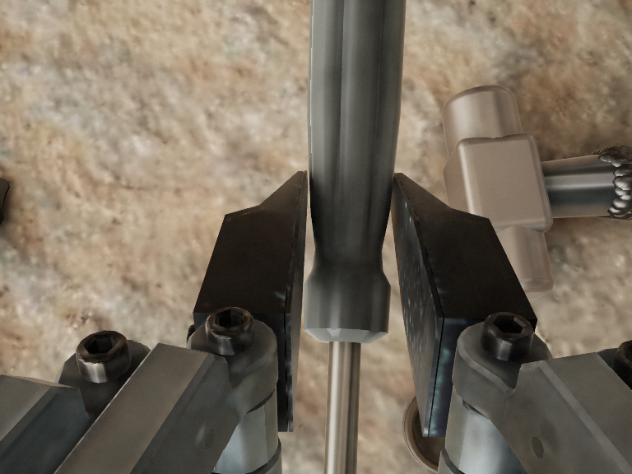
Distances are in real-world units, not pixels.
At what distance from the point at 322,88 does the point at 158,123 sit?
0.15m

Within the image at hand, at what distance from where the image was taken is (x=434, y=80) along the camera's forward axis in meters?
0.26

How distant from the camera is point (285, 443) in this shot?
0.722 ft

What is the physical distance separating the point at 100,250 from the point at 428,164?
5.40 inches

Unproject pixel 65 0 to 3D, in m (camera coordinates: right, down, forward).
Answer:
(-0.112, -0.105, 0.268)

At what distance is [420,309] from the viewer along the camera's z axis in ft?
0.28

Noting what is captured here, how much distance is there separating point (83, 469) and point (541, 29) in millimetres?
274

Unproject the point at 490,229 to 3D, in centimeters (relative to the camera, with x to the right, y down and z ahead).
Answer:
(2.6, -0.1, 9.2)

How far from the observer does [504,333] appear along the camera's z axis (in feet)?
0.21

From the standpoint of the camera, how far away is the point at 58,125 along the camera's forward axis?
25.2 centimetres

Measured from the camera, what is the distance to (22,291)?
23.4cm

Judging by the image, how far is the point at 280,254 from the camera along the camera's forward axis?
0.09m

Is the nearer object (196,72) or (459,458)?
(459,458)

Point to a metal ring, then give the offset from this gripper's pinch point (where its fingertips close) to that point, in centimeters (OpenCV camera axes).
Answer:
[416,450], offset (2.8, 8.7, 8.0)

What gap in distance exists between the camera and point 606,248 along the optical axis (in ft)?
0.79

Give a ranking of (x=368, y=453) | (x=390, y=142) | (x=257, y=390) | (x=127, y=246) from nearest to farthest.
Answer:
1. (x=257, y=390)
2. (x=390, y=142)
3. (x=368, y=453)
4. (x=127, y=246)

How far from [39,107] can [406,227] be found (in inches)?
8.16

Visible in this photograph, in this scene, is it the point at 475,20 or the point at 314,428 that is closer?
the point at 314,428
